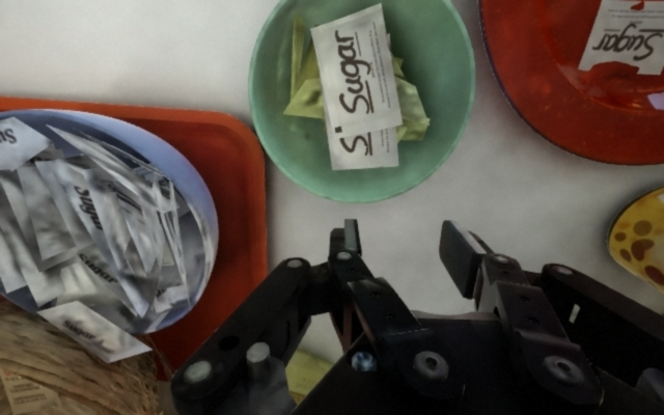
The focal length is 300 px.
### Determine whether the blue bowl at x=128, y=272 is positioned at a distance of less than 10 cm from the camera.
no

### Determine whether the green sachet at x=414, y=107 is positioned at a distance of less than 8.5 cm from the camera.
no

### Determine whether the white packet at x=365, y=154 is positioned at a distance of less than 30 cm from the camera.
yes

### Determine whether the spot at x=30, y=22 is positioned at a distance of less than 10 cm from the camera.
no

